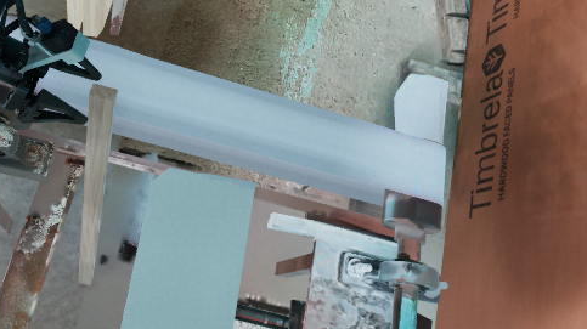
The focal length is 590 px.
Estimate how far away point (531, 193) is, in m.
1.492
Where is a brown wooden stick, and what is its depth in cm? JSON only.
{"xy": [99, 97], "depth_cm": 77.7}
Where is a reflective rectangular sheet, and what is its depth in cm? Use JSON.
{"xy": [192, 308], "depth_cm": 93.0}
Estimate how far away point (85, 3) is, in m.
1.617
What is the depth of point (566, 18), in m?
1.581
